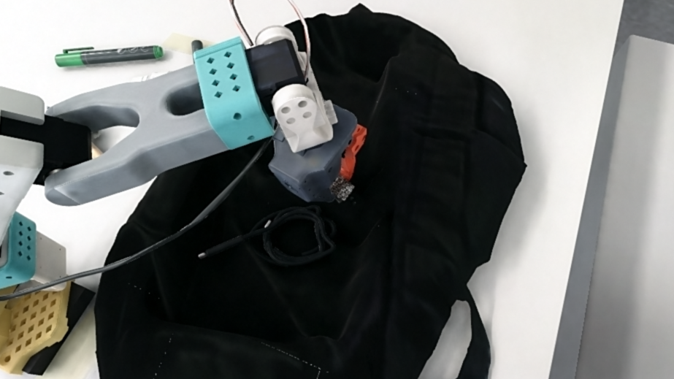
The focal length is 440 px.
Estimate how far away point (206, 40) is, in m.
0.551
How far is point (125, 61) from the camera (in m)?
0.535
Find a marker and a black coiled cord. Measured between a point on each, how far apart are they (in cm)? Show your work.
Marker: pixel (123, 55), depth ≈ 52.7 cm
Black coiled cord: pixel (275, 255), depth ≈ 38.8 cm
Offset in the image plane ≈ 29.9 cm
Depth offset = 52.7 - 38.8 = 13.9 cm
Total distance = √(offset in the image plane² + depth offset²) = √(29.9² + 13.9²) = 33.0 cm
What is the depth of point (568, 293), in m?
0.578
